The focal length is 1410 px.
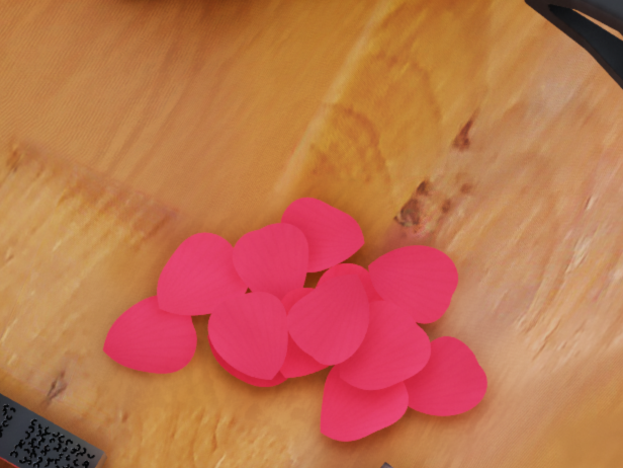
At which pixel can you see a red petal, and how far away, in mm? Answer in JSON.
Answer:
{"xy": [344, 298], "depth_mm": 620}

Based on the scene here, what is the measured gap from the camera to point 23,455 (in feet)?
1.940

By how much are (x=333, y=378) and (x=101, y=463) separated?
4.19 inches

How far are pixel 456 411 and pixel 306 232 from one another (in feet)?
0.348

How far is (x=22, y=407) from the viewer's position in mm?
596

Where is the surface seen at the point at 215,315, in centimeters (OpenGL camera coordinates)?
(-4.2, -3.6, -62.3)

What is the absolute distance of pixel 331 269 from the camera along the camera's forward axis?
63.4 cm

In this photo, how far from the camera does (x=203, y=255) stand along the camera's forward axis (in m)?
0.641

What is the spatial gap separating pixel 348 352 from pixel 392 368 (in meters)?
0.024

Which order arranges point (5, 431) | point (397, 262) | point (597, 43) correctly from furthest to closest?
point (397, 262) → point (5, 431) → point (597, 43)

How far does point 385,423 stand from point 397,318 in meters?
0.047

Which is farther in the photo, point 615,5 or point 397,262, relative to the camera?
point 397,262

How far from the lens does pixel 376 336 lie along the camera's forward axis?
2.044 ft

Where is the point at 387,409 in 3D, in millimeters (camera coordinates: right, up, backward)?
(33, -76, -615)

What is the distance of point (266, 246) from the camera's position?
2.098ft

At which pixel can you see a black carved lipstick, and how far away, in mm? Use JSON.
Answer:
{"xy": [65, 458], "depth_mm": 592}

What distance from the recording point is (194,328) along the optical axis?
24.73 inches

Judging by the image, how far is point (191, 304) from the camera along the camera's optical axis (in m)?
0.632

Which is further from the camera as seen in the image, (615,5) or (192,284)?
(192,284)
